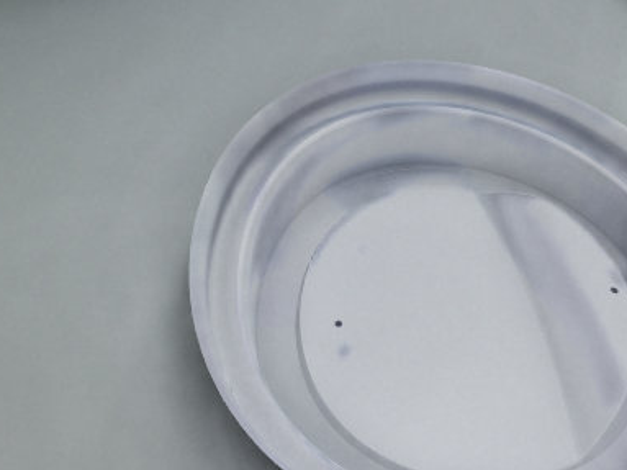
<question>What's the distance to pixel [352, 279] from the camera position? Measure in mm.</question>
<answer>151 mm.</answer>
<question>Camera distance of pixel [462, 85]? Measure in mm.</question>
<answer>165 mm.</answer>
<question>From where this photo was taken, how far away is the white lid seen at [487, 256]? Measure in mm.</question>
<answer>154 mm.</answer>
<question>If I'm looking through this camera, how far away is pixel [457, 185]? Measure in mm.</question>
<answer>170 mm.</answer>
<question>What's the camera's distance to pixel [378, 320]? Measure in mm.</question>
<answer>145 mm.</answer>
<question>In three-dimensional space, how far apart are the white lid seen at [487, 256] and pixel [378, 320]? Measure in mm.</question>
<answer>26 mm.</answer>
